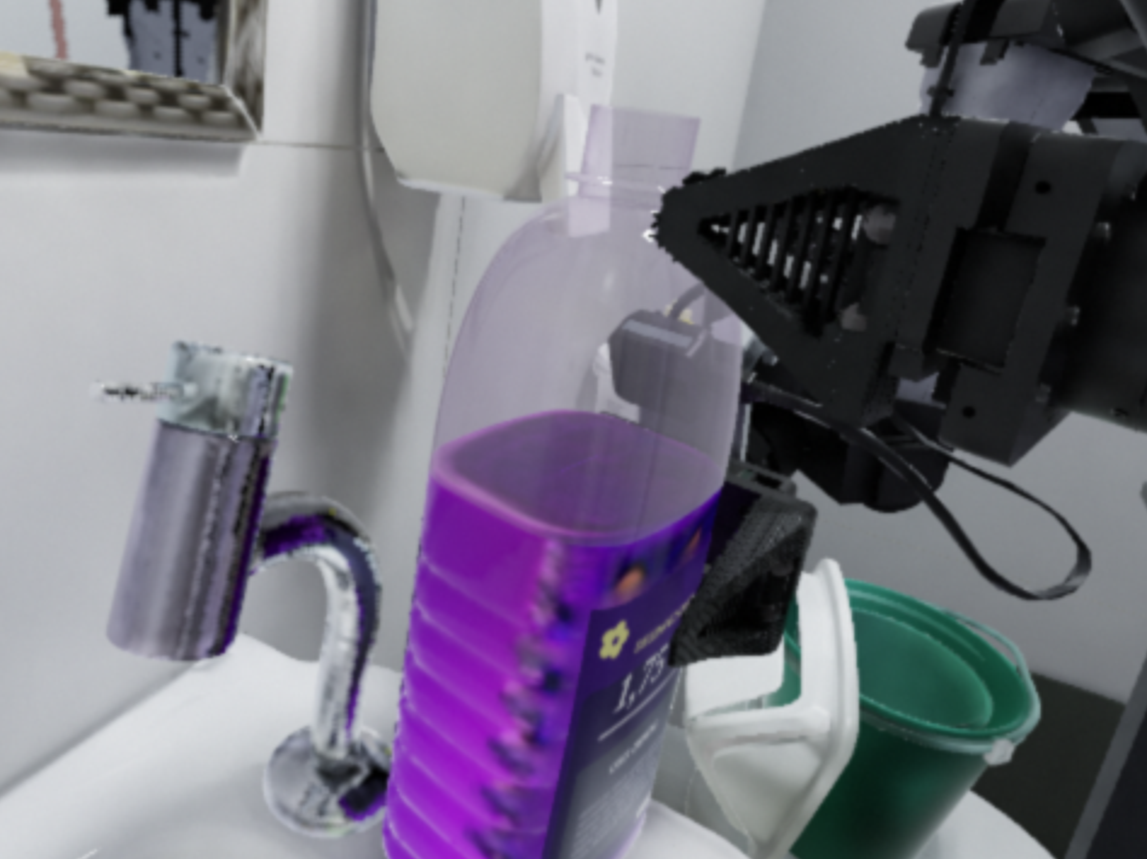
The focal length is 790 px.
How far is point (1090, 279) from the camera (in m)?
0.157
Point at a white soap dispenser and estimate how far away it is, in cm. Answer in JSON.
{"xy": [473, 1], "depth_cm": 37.3}
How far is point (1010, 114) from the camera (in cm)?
38.1
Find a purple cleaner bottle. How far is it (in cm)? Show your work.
Pixel: (490, 739)
Opposite edges: (428, 471), (713, 519)
Apparent size = √((713 − 428)² + (519 − 471)²) = 289 px
Physical size ≈ 10.3 cm
Depth = focal length × physical size ÷ apparent size = 790 × 10.3 ÷ 289 = 28.2 cm
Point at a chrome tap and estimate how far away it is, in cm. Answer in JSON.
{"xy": [199, 584], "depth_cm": 18.6}
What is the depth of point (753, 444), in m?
0.394
